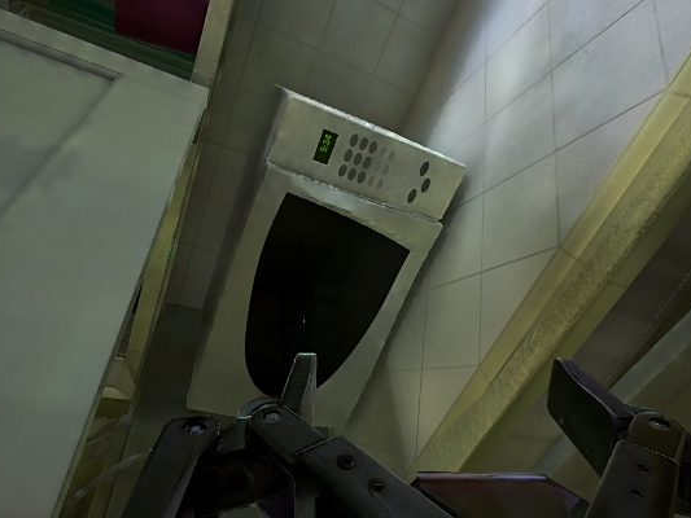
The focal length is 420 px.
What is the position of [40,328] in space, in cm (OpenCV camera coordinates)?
(-13.6, 3.1, 19.1)

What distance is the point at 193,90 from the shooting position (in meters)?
0.416

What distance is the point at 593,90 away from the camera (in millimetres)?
402

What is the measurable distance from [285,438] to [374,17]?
774 mm

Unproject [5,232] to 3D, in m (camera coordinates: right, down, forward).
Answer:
(-0.173, -0.014, 0.218)

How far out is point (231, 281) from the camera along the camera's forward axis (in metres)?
0.526

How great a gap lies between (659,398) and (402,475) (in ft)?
0.985

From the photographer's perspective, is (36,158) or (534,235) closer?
(36,158)

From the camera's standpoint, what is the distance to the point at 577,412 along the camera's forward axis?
0.134m

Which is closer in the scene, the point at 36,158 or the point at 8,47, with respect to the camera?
the point at 36,158

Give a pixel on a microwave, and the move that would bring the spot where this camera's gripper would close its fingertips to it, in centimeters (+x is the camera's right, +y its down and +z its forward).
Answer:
(305, 262), offset (-8.4, -3.9, 36.1)

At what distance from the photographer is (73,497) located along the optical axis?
0.465 meters

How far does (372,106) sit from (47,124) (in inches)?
23.26

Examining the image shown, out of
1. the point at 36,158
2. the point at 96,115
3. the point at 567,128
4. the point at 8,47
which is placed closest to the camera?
the point at 36,158

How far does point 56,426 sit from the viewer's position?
0.547 feet

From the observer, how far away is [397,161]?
1.671 ft

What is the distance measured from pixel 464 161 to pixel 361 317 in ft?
0.865

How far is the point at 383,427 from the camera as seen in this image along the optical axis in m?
0.594
